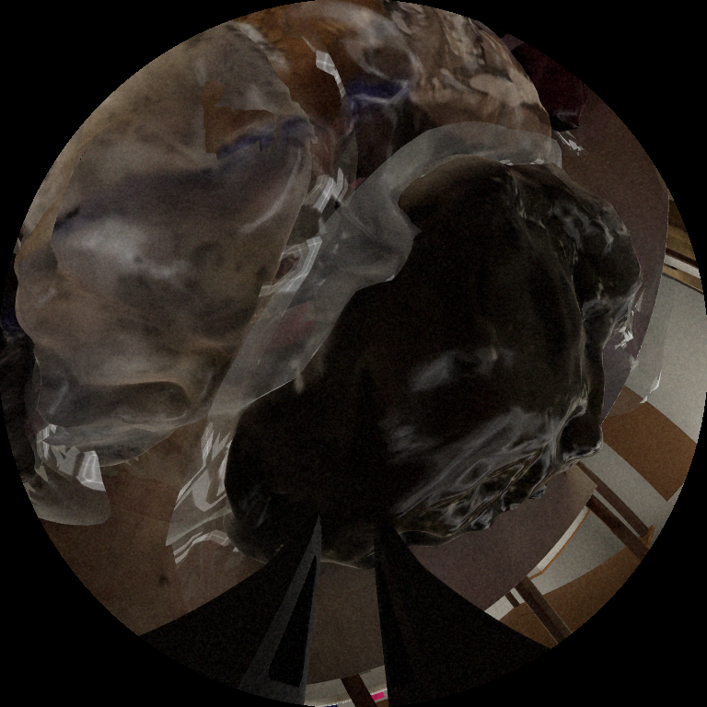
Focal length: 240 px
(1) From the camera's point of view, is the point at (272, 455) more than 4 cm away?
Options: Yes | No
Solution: Yes
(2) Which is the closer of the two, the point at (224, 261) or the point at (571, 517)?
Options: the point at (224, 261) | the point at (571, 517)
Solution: the point at (224, 261)
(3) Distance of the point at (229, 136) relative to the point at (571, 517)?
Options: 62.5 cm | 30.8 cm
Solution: 30.8 cm
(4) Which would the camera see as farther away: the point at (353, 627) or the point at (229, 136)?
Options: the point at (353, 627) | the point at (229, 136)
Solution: the point at (353, 627)
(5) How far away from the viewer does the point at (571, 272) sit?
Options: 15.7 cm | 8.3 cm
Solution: 8.3 cm
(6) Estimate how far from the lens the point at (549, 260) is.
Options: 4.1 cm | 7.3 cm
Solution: 7.3 cm
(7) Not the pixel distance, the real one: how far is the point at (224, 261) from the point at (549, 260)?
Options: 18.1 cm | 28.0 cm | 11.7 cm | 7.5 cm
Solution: 11.7 cm
